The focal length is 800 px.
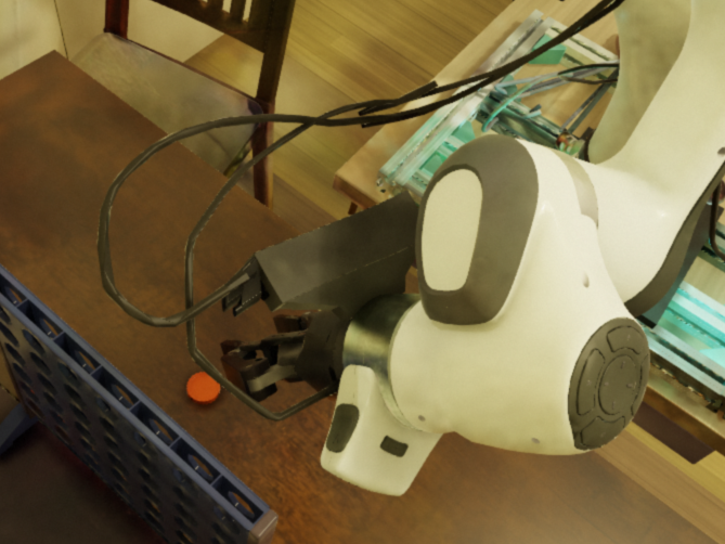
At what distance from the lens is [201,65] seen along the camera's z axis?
2.084m

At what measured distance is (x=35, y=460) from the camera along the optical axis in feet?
2.346

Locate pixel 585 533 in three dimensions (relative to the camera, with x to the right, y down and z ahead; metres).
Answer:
(0.211, 0.248, 0.761)

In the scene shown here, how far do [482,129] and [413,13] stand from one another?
1.402 metres

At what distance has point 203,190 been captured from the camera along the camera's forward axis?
2.985 ft

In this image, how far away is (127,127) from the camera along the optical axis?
3.091ft

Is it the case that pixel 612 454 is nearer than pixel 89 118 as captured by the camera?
No

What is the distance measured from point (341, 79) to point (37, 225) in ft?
4.572

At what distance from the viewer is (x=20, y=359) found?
0.602 m

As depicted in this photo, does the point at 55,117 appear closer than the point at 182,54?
Yes

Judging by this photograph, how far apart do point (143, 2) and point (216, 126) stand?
146.8 cm

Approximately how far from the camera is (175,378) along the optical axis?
2.553ft

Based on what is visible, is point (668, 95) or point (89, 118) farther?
point (89, 118)

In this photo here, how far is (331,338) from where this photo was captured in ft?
1.786

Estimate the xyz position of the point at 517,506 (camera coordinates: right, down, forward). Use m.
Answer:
(0.147, 0.223, 0.764)

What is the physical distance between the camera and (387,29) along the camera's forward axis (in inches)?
88.80

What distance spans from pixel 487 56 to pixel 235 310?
81.2cm
